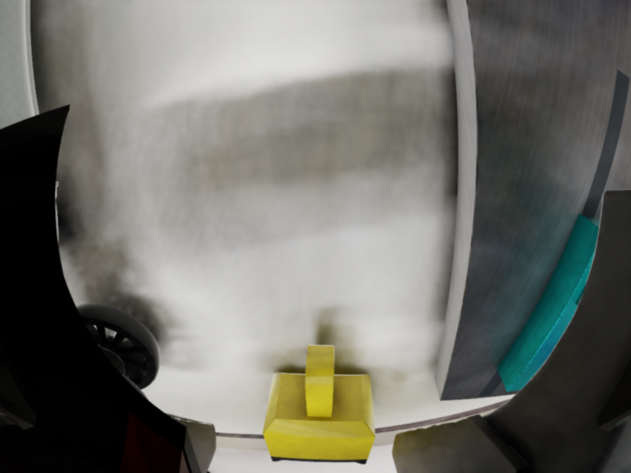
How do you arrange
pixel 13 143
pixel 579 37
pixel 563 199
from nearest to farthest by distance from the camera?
pixel 13 143
pixel 579 37
pixel 563 199

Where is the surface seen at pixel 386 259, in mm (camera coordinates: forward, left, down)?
(106, -25, 8)

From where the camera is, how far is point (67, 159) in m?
0.092

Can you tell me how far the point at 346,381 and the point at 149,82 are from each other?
5.47 inches

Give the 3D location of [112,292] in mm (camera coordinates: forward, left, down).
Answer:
(121, 95, 26)

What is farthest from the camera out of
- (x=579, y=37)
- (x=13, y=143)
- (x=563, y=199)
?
(x=563, y=199)

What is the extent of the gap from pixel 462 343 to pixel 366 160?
7.8 cm

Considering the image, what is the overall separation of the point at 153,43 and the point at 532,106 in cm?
11.3

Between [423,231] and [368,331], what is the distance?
49 mm

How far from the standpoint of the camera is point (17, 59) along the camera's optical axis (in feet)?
0.178

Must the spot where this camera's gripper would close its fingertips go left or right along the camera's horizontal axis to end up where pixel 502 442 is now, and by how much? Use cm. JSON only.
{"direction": "right", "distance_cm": 3.9}

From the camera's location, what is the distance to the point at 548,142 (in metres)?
0.069

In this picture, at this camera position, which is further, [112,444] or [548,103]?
[548,103]

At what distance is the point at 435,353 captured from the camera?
0.128m

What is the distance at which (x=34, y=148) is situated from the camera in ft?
0.037

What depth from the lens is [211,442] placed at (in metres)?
0.094

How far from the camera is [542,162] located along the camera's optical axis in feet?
0.235

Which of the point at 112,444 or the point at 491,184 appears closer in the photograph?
the point at 112,444

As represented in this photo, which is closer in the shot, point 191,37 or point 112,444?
point 112,444

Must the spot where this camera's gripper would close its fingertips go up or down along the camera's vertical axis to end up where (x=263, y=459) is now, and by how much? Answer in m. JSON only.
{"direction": "down", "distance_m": 0.082}

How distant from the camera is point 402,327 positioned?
12.1 cm

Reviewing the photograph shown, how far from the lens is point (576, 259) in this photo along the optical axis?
0.252ft

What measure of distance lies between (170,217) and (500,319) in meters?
0.127

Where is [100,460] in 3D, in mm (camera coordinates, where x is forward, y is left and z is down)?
(13, 14, 14)

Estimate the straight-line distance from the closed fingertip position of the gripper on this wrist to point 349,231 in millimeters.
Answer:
76

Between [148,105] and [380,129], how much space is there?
0.074m

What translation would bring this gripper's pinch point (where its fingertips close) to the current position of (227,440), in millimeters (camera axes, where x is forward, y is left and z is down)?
(75, 56, 68)
